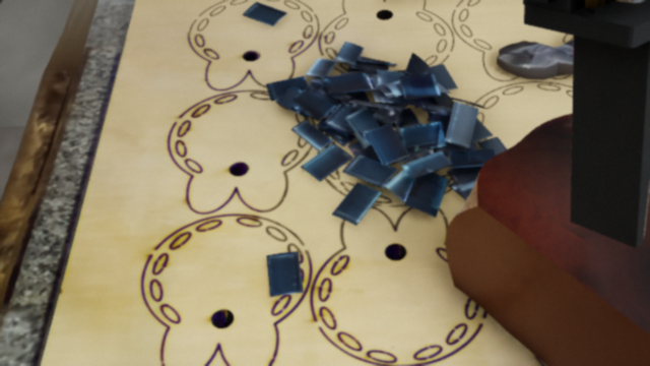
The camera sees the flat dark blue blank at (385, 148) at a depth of 18.3 in.
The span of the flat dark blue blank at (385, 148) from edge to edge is 0.6 in.
